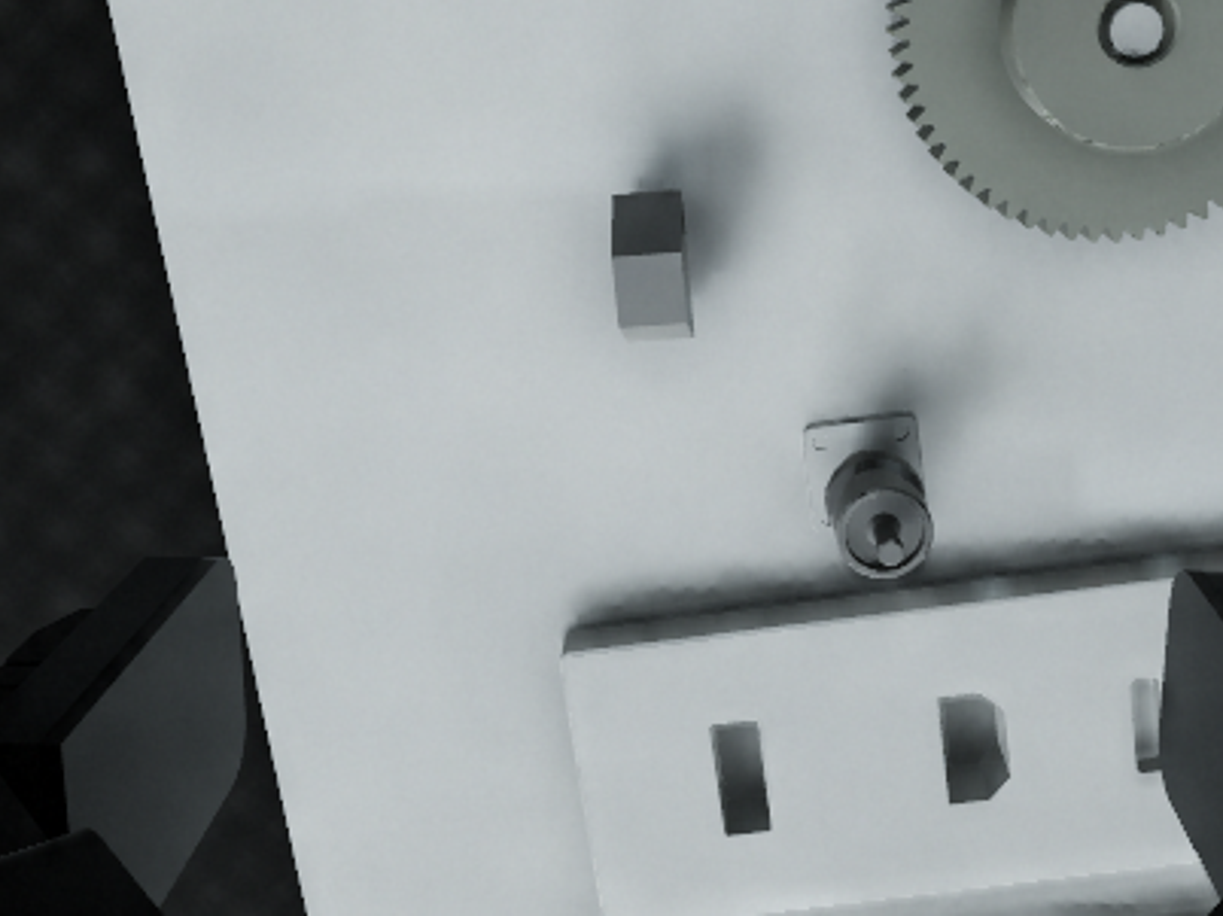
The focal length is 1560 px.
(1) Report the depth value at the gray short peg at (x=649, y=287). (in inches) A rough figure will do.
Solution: 8 inches
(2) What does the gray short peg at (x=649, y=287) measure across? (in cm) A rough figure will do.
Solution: 1 centimeter
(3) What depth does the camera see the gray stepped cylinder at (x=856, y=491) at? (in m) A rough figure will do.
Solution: 0.22 meters
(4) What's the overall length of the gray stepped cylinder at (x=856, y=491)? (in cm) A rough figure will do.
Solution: 2 centimeters
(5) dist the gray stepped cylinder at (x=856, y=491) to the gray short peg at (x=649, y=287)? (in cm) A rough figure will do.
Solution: 4 centimeters
